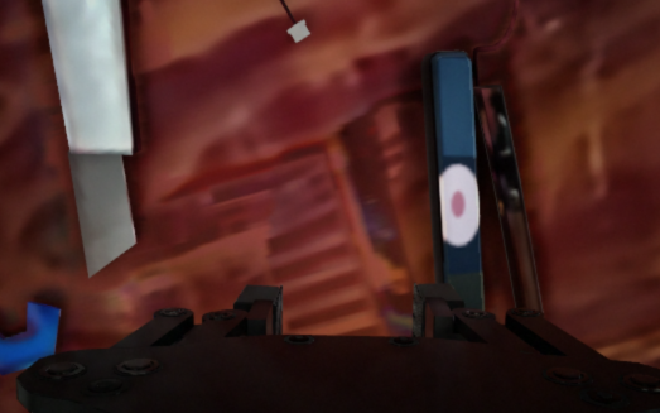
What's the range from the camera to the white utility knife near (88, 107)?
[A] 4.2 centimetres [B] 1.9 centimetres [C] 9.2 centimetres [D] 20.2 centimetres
[D] 20.2 centimetres
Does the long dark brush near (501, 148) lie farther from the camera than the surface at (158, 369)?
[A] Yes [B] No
[A] Yes
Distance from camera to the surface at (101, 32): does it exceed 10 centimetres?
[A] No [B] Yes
[B] Yes
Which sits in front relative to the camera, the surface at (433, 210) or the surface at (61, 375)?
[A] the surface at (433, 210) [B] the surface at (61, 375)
[B] the surface at (61, 375)
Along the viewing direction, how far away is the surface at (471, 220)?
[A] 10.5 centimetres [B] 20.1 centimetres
[B] 20.1 centimetres
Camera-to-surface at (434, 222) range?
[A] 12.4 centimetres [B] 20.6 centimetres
[B] 20.6 centimetres
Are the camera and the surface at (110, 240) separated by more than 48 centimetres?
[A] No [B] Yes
[A] No
